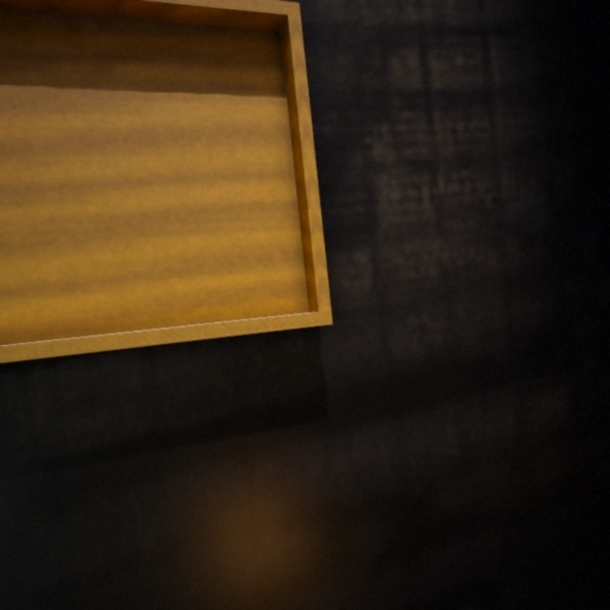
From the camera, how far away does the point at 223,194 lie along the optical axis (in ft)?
0.935

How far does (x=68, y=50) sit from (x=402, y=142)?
0.684ft

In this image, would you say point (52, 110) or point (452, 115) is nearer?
point (52, 110)

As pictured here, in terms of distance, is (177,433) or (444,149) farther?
(444,149)

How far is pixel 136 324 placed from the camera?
26.7 centimetres

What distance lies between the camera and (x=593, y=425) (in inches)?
14.89

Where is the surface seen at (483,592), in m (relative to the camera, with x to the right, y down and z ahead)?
(0.125, 0.201, 0.340)

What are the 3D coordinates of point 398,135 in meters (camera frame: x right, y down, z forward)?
(0.064, -0.116, 0.333)

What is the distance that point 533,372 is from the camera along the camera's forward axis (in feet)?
1.187

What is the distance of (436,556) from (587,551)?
5.30 inches

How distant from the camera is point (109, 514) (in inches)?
10.48

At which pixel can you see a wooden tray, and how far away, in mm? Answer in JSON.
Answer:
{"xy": [309, 233], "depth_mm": 285}

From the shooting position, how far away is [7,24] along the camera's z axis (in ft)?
0.829

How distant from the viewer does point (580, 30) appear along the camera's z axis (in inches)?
15.37

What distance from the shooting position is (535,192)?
1.211 feet

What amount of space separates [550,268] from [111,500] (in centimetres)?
33.8

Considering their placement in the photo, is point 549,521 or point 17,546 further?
point 549,521

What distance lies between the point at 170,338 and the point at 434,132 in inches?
9.06
